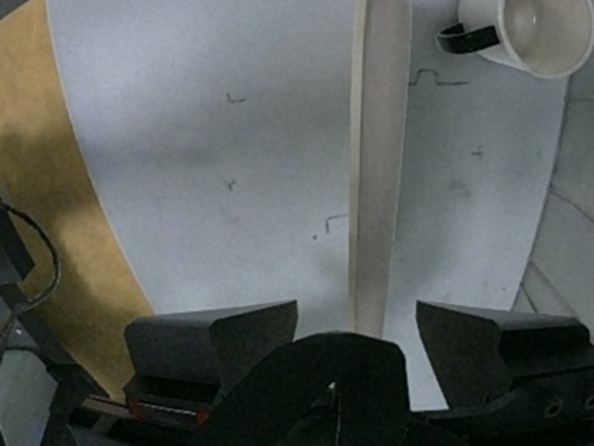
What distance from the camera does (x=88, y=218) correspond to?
400 millimetres

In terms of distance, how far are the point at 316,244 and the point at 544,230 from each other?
0.285m

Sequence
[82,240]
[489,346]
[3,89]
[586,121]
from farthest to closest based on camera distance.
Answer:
[82,240], [3,89], [586,121], [489,346]

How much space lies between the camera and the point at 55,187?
37.5 centimetres

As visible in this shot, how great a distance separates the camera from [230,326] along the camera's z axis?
0.093 metres

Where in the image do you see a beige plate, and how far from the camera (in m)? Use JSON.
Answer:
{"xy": [369, 218], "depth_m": 0.119}

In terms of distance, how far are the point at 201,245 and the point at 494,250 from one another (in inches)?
14.13

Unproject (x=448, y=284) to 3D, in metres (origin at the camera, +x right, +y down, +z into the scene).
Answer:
(0.198, 0.080, 0.417)

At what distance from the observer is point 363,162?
108mm

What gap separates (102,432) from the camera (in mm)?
73

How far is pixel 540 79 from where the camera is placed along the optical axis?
0.885ft

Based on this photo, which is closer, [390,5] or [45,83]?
[390,5]

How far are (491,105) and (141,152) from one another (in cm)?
35.3

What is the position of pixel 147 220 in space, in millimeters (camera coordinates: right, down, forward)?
(-171, -6, 370)

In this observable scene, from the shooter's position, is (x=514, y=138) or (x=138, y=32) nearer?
(x=138, y=32)

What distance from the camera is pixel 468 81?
28.1 cm

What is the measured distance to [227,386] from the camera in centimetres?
8.8

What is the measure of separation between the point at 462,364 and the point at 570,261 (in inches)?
12.94

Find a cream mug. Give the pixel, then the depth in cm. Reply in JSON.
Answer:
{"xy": [517, 15], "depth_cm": 23.6}
